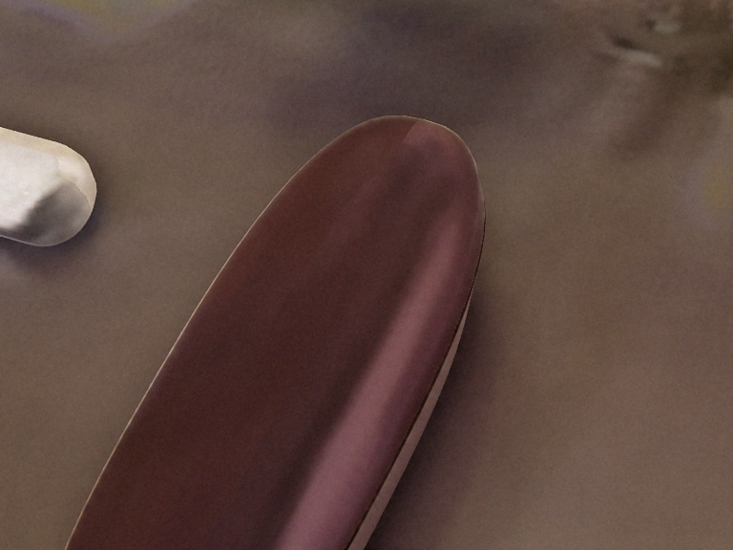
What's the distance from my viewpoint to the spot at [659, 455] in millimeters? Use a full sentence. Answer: The distance between the lens and the spot at [659, 455] is 608 mm.
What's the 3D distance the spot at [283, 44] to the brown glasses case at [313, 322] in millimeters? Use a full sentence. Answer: The real-world distance between the spot at [283, 44] and the brown glasses case at [313, 322] is approximately 122 mm.
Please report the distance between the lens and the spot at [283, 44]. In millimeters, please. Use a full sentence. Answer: Looking through the camera, the spot at [283, 44] is about 693 mm away.
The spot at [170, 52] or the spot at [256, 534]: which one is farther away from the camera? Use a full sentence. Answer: Measured from the camera, the farther of the spot at [170, 52] and the spot at [256, 534] is the spot at [170, 52].
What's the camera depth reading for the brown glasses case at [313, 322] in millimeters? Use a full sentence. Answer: From where the picture was taken, the brown glasses case at [313, 322] is about 590 mm away.
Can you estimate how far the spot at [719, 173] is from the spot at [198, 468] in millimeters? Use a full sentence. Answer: The actual distance between the spot at [198, 468] and the spot at [719, 173] is close to 147 mm.
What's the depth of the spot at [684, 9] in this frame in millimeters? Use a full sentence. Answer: The photo places the spot at [684, 9] at a depth of 679 mm.
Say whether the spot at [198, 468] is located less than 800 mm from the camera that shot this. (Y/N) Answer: Y
